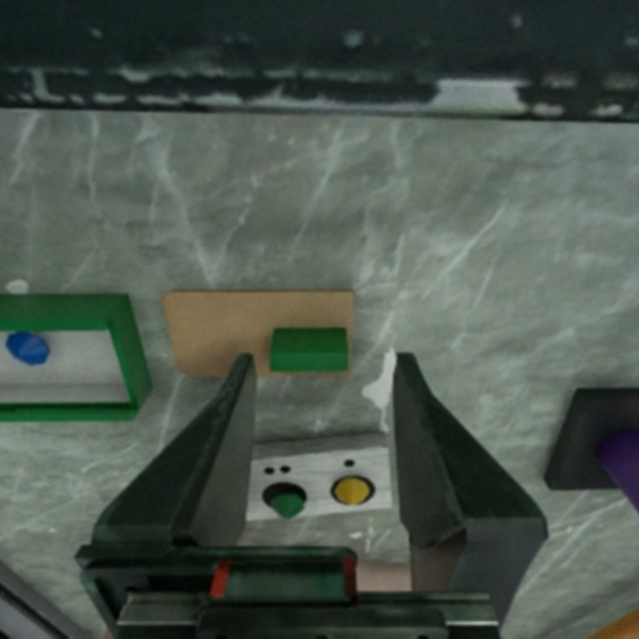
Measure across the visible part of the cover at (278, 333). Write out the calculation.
Physical size ≈ 8.6 cm
Edge pixels: (169, 333), (352, 333)
Size in pixels = 352 − 169 = 183 px
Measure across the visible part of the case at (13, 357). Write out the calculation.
Physical size ≈ 5.9 cm
Edge pixels: (13, 294), (14, 421)
Size in pixels = √((14 − 13)² + (421 − 294)²) = 127 px
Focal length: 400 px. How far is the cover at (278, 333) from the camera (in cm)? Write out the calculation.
Depth = focal length × physical size ÷ size in pixels = 400 × 8.6 ÷ 183 = 18.8 cm
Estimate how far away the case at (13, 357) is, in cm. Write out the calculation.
Depth = focal length × physical size ÷ size in pixels = 400 × 5.9 ÷ 127 = 18.6 cm
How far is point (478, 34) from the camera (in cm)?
13.5
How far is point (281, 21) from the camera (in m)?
0.132
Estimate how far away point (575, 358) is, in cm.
20.3
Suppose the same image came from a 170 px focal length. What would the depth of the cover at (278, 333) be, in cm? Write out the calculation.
Depth = focal length × physical size ÷ size in pixels = 170 × 8.6 ÷ 183 = 8.0 cm
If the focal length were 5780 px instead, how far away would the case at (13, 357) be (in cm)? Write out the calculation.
Depth = focal length × physical size ÷ size in pixels = 5780 × 5.9 ÷ 127 = 268.5 cm
